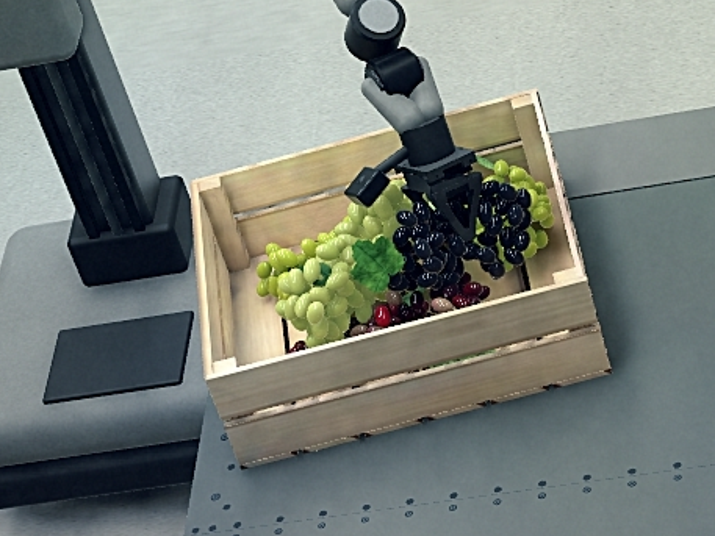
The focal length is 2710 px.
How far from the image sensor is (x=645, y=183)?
329.9 cm

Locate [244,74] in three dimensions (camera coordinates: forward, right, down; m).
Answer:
(4.576, -0.190, -0.327)

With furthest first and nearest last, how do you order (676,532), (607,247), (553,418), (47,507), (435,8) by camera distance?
(435,8)
(47,507)
(607,247)
(553,418)
(676,532)

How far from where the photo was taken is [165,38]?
472.6cm

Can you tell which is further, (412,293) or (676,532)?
(412,293)

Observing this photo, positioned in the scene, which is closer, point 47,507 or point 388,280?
point 388,280

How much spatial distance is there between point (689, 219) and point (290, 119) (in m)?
1.33

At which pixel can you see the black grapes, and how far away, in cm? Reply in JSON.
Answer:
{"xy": [384, 271], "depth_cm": 305.2}

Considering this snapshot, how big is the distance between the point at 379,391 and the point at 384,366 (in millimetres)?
36

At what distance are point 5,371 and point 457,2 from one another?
3.888 ft

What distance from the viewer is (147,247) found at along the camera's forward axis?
3.83 meters

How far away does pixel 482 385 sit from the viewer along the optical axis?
304.3cm

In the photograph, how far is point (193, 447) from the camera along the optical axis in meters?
3.70

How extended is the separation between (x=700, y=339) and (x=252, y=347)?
54.5cm

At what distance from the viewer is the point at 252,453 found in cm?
307.4

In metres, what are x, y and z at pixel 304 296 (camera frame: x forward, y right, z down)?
(3.076, -0.060, 0.032)

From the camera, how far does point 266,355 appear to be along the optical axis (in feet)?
10.56

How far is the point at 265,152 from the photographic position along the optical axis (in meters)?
4.39
